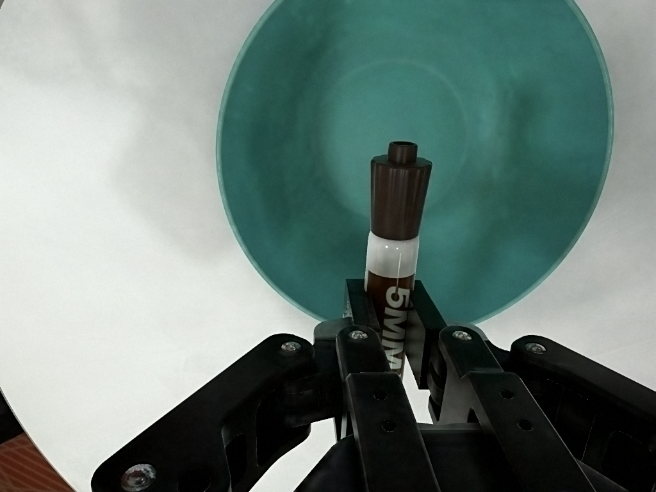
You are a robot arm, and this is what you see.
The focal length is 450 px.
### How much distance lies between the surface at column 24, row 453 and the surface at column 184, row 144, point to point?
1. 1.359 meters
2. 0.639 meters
2.

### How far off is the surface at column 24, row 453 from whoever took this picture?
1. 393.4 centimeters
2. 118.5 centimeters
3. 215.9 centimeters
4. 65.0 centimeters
4.

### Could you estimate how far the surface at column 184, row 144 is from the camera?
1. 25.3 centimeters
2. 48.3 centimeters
1.

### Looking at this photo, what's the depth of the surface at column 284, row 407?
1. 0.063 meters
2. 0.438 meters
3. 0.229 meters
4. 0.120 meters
4.

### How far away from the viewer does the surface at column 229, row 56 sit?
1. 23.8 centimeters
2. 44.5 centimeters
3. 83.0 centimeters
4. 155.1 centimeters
1.

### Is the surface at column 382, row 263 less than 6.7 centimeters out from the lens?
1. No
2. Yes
1.

